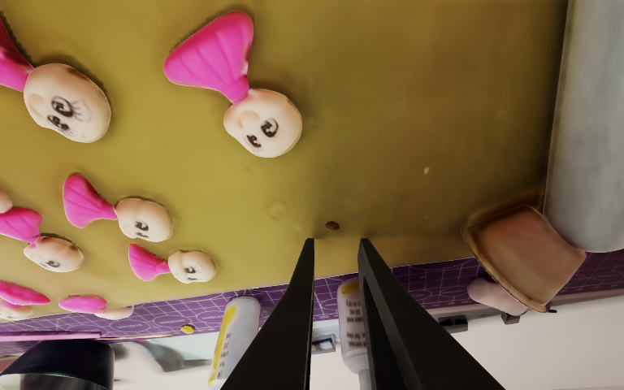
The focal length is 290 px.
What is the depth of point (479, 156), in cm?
10.2
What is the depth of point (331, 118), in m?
0.091
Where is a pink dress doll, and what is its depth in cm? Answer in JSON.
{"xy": [58, 110], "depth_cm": 8.3}
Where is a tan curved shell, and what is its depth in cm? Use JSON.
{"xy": [514, 235], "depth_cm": 10.7}
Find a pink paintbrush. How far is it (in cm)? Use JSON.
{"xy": [73, 334], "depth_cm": 22.3}
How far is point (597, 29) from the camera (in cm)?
6.2
